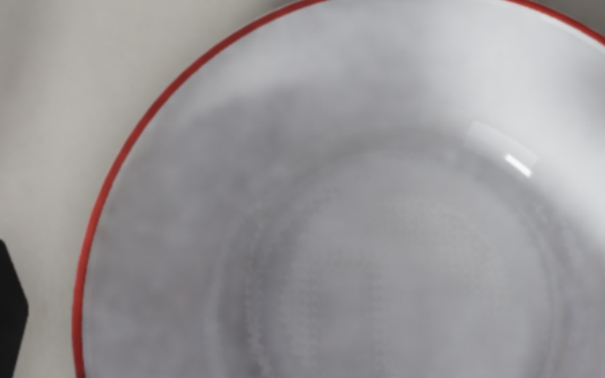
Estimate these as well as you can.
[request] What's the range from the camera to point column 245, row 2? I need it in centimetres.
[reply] 12.5 cm
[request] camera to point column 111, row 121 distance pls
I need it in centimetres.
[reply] 12.3 cm
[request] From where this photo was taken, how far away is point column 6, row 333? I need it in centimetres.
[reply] 9.4 cm
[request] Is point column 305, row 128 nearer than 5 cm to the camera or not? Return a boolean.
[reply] false
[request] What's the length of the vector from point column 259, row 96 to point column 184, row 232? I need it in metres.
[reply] 0.023 m
